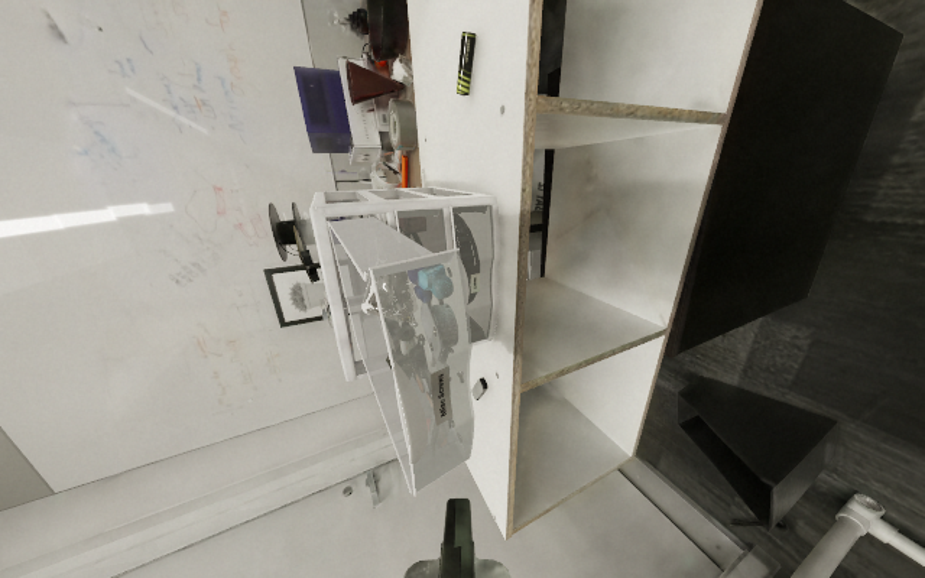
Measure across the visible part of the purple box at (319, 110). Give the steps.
Actual size ~ 10.5 cm
Opposite edges: (303, 113), (345, 106)
Size in pixels = sqrt((345 - 303)**2 + (113 - 106)**2) = 43 px
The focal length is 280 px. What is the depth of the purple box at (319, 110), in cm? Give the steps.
Distance from the camera = focal length * actual size / size in pixels = 280 * 10.5 / 43 = 68.4 cm
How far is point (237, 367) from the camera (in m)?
1.22
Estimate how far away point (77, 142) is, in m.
0.84
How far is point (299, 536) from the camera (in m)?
1.03
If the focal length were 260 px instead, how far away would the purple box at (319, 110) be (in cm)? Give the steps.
Distance from the camera = focal length * actual size / size in pixels = 260 * 10.5 / 43 = 63.5 cm
